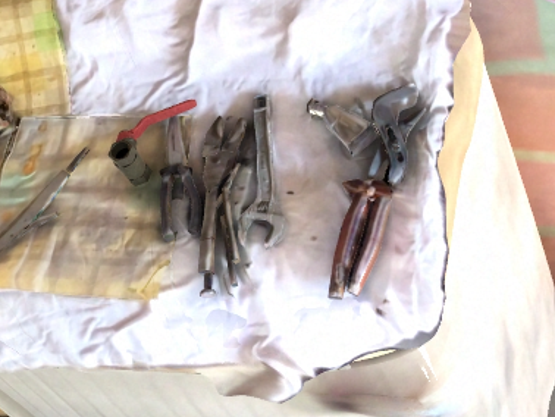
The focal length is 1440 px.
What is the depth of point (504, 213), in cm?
177.7
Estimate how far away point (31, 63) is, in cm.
168.9
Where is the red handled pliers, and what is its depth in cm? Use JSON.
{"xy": [360, 204], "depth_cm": 146.3}
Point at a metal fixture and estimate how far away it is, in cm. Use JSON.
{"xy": [353, 124], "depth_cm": 151.1}
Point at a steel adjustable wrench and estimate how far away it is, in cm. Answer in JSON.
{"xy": [265, 198], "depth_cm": 151.8}
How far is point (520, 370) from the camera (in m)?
1.91
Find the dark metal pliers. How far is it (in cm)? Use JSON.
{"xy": [226, 157], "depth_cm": 155.6}
